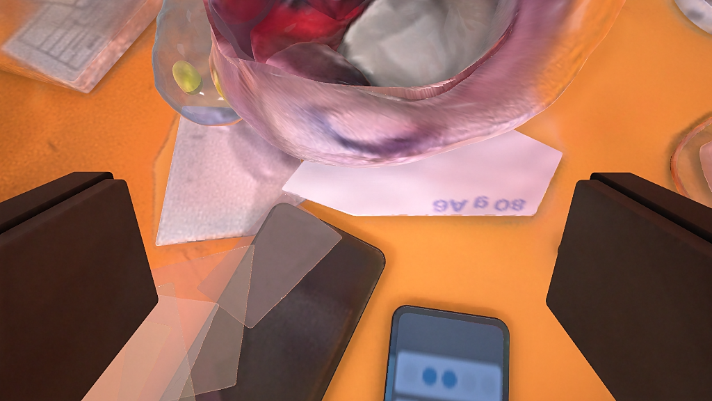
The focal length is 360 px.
- Q: fingertip offset to the clear plastic sheets at pixel (195, 328) in gripper frame?
A: 88 millimeters left, then 107 millimeters down, then 91 millimeters forward
B: 88 millimeters right, then 107 millimeters up, then 91 millimeters forward
C: 88 millimeters left, then 107 millimeters up, then 91 millimeters forward
D: 88 millimeters right, then 107 millimeters down, then 91 millimeters forward
- A
- How far laterally do the gripper fingers have to travel to be aligned with point (334, 167), in mm?
- 14 millimeters left
- Tell me the along-axis distance from the gripper's tips to point (334, 167).
A: 165 millimeters
B: 84 millimeters
- A
- how far to strafe and how far to raise or lower to aim at point (267, 44)
A: 47 millimeters right, then 35 millimeters up
B: 47 millimeters right, then 35 millimeters down
C: 47 millimeters left, then 35 millimeters up
D: 47 millimeters left, then 35 millimeters down
- C
- how far is point (71, 31) off the gripper centerline, left or right?
A: 201 millimeters left
B: 201 millimeters right
- A
